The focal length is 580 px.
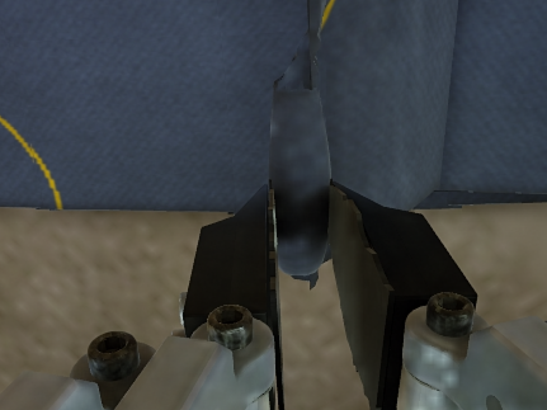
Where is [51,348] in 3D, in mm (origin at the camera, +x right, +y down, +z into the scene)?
(-109, 71, 284)

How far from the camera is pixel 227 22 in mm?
202

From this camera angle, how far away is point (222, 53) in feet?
0.678

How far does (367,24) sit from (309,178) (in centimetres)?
4.7

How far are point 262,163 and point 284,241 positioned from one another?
0.332 ft

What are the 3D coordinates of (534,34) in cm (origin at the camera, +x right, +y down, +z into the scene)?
(8.1, -5.3, 18.2)

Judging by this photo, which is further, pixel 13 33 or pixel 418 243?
pixel 13 33

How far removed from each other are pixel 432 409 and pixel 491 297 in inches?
7.45

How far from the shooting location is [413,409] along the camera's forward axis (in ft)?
0.235

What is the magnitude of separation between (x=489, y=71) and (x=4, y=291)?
0.754 feet

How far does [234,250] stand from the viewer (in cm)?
9.0

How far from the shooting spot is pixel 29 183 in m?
0.237

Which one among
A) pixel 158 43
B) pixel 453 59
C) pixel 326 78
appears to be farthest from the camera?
pixel 158 43

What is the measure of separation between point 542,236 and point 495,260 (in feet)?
0.066

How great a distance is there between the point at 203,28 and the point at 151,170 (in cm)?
5.9

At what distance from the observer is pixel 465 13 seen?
0.179 meters

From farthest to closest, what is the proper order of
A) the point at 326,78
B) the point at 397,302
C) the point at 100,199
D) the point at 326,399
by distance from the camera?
the point at 326,399 → the point at 100,199 → the point at 326,78 → the point at 397,302

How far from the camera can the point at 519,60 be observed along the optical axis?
0.606 feet

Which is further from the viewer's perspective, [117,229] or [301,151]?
[117,229]

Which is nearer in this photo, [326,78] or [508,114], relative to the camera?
[326,78]

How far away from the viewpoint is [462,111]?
19.1 cm

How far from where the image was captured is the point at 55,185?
0.236 meters

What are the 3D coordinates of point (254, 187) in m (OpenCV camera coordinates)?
(-0.007, -0.007, 0.226)
